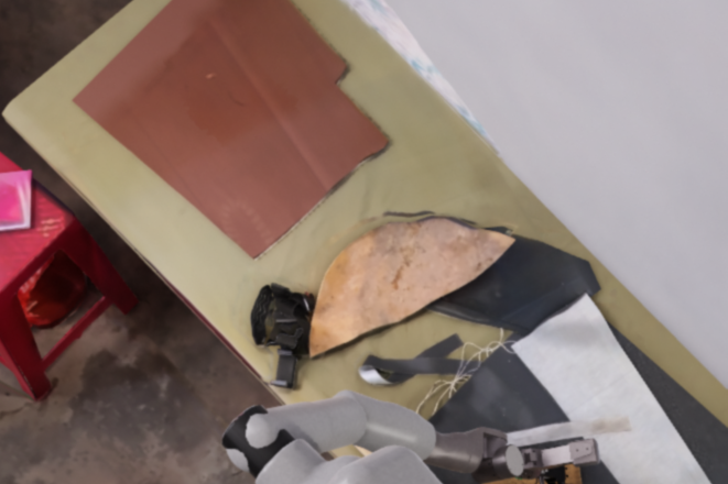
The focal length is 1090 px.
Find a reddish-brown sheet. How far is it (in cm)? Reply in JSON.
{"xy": [200, 75], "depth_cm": 247.1}
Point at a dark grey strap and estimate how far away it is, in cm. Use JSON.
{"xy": [425, 359], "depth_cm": 228.0}
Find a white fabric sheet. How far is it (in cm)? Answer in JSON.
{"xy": [640, 463], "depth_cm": 219.9}
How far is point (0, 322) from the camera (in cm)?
248.9
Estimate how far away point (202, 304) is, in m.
2.320
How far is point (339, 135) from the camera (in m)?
2.422
